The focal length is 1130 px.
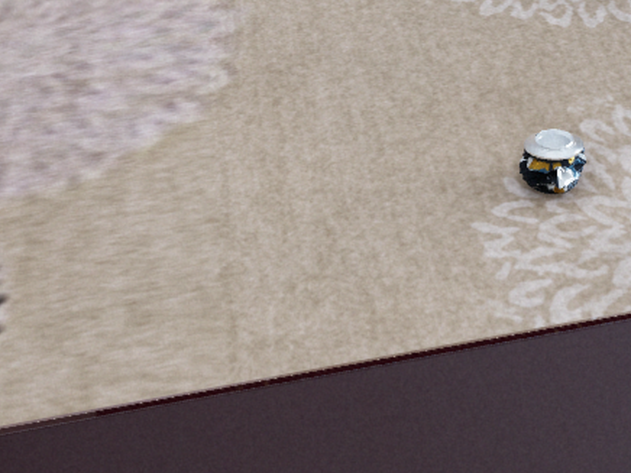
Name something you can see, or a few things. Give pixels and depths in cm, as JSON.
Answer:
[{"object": "small crumpled container", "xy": [555, 171], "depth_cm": 116.7}]

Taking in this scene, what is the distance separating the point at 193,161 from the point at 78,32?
1.077 feet

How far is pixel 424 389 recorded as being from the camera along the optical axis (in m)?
0.457

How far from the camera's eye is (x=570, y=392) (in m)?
0.447

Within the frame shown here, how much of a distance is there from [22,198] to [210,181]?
8.26 inches

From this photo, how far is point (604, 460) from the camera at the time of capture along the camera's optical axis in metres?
0.423

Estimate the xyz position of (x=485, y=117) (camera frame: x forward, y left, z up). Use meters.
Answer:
(1.291, -0.196, 0.136)

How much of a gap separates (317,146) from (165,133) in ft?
0.605

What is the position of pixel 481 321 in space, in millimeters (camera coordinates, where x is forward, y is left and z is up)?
(1081, -158, -82)

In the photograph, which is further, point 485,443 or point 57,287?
point 57,287

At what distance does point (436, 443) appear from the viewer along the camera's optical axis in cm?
43.8

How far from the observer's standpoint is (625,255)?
3.667ft

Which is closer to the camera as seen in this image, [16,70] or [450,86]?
[450,86]

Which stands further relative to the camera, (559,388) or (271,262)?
(271,262)

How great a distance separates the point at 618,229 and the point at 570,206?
58mm

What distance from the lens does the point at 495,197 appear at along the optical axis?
1.198m

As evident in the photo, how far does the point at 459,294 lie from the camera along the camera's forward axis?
3.637ft

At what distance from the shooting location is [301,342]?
1091 millimetres
